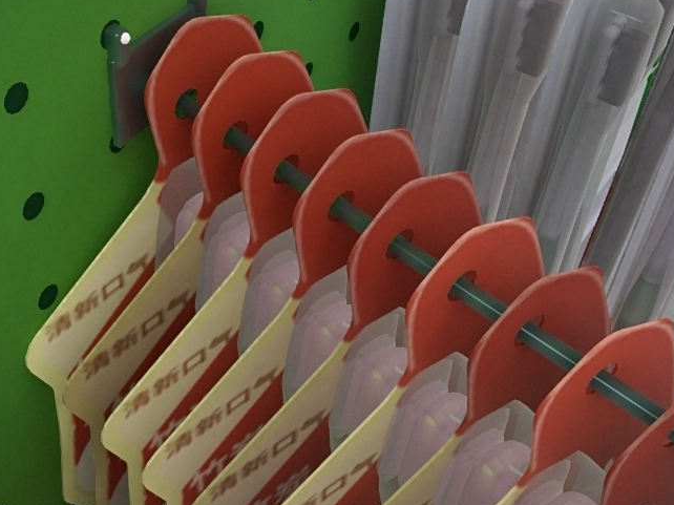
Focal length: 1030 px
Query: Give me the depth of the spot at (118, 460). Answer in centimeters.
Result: around 23.7 centimeters
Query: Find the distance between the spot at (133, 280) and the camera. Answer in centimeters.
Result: around 22.6 centimeters
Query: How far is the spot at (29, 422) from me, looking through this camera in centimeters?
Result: around 22.3 centimeters
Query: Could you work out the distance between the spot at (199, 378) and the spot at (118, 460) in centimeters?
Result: around 3.6 centimeters
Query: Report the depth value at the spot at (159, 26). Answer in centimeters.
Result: around 20.1 centimeters
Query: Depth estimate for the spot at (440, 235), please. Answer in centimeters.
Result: around 19.8 centimeters
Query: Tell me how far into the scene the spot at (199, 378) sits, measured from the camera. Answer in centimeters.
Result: around 21.9 centimeters
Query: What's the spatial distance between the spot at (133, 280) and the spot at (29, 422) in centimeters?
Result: around 3.8 centimeters
